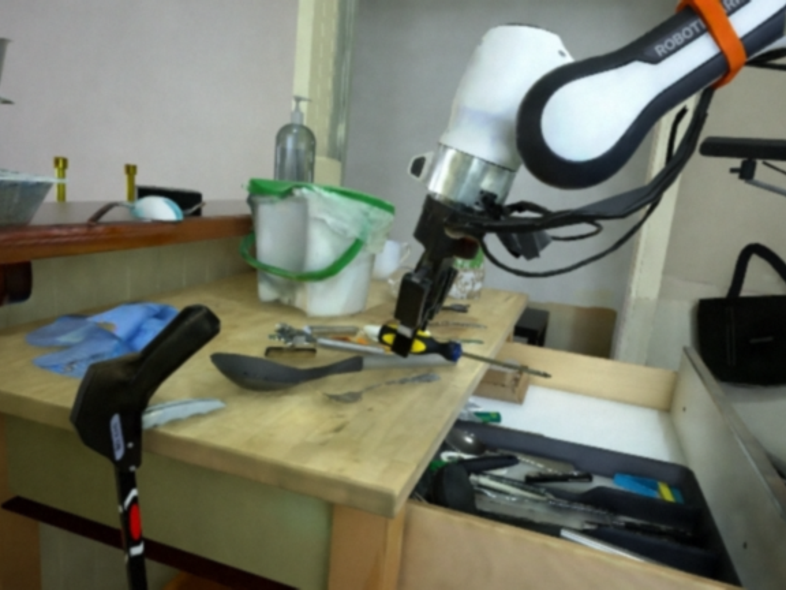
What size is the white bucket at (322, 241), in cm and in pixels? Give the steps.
Actual size ~ 27.7 cm
Opposite edges: (240, 243), (376, 255)
Size in the image = sqrt((376 - 240)**2 + (255 - 243)**2) = 137 px
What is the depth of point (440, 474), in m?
0.740
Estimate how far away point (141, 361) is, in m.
0.536
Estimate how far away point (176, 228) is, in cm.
93.4
